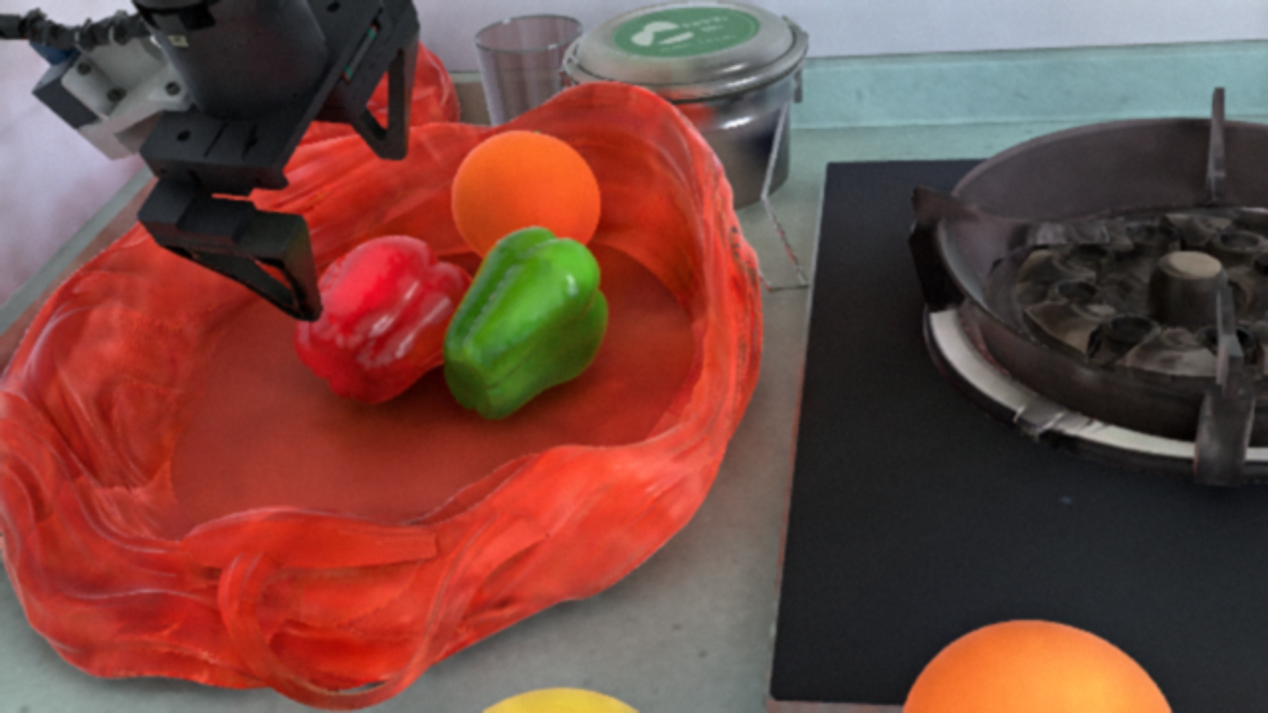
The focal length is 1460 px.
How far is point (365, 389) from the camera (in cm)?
67.5
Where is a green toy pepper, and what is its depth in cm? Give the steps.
Location: (561, 315)
Opposite edges: (480, 415), (576, 240)
Apparent size = √((576 − 480)² + (415 − 240)²) = 200 px
Actual size ≈ 9.0 cm
Depth = focal length × actual size / apparent size = 1460 × 9.0 / 200 = 65.7 cm
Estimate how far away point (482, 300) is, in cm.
65.2
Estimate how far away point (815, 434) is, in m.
0.62
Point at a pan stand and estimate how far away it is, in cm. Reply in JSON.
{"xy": [1078, 159], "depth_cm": 72.4}
